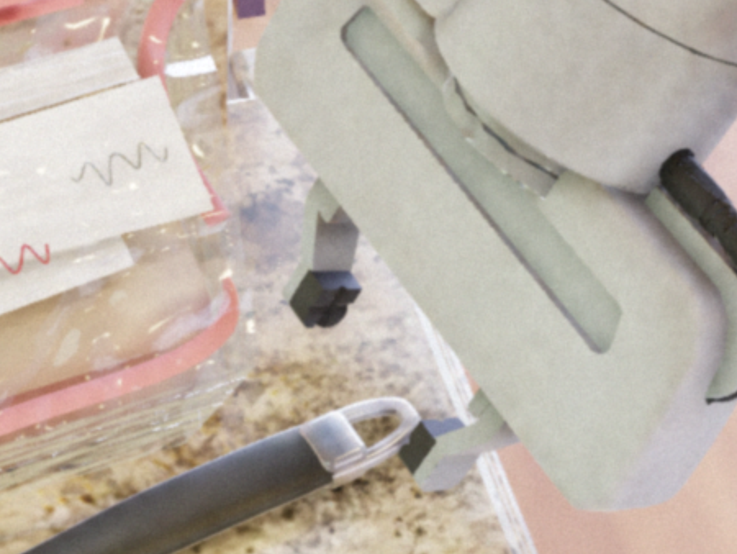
Find the depth of the spot at <444, 392>. Round it.

Close to 28 inches.

Is the clear plastic package at pixel <72, 220> less than 10 inches from the camera?

No

How far apart are the clear plastic package at pixel <72, 220> and the spot at <225, 482> in real space, point to point? Round it.

Estimated: 4 inches.

